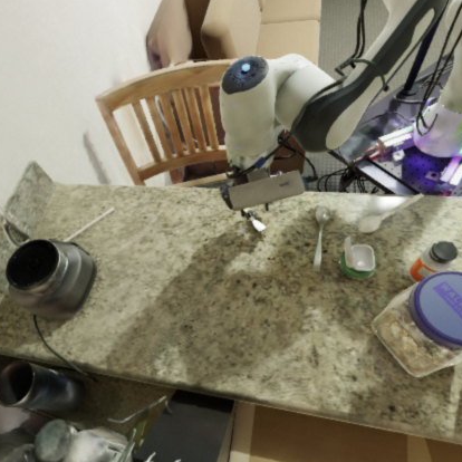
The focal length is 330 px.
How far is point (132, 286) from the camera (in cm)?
78.7
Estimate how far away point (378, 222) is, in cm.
73.1
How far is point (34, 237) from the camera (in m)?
0.920
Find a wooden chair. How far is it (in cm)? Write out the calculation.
Position in the image: (201, 154)
Endpoints: (163, 68), (194, 163)
Size in pixels = sqrt((194 - 163)^2 + (163 - 68)^2) = 100 px
Real size: about 36.6 cm
Distance = focal length * real size / size in pixels = 330 * 36.6 / 100 = 120.8 cm
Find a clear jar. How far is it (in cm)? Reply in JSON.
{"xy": [421, 347], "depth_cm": 50.6}
